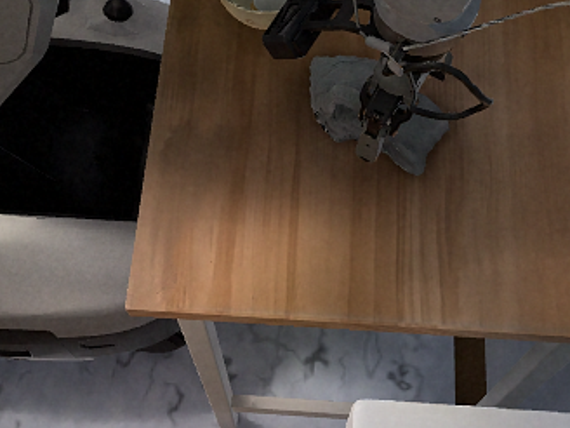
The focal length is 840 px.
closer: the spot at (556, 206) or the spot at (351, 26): The spot at (351, 26).
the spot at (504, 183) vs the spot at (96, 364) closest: The spot at (504, 183).
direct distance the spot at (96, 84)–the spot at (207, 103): 60.1 centimetres.
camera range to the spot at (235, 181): 81.8 centimetres.
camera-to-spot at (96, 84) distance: 139.8 centimetres.
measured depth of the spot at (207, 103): 85.6 centimetres.
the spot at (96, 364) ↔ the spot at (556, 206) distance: 94.2 centimetres.
